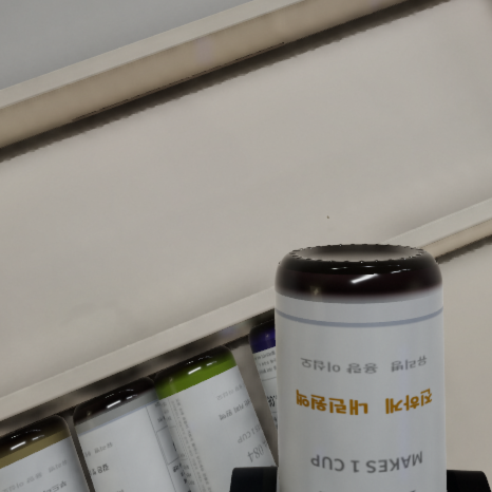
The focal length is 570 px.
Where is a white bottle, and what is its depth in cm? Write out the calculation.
Position in the image: (340, 377)
Endpoints: (277, 422), (445, 419)
Apparent size = √((445 - 277)² + (422 - 419)²) = 168 px
Physical size ≈ 2.2 cm
Depth = focal length × physical size / apparent size = 570 × 2.2 / 168 = 7.5 cm
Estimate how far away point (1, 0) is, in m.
0.21
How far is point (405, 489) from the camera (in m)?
0.07
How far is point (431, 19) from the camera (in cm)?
21.1
